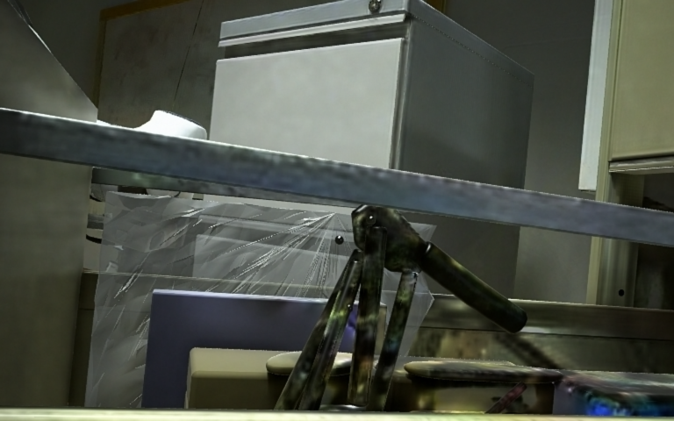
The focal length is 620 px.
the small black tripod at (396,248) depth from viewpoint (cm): 35
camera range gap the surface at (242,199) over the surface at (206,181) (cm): 83
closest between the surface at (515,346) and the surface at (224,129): surface at (515,346)
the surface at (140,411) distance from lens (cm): 16
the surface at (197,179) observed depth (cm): 18
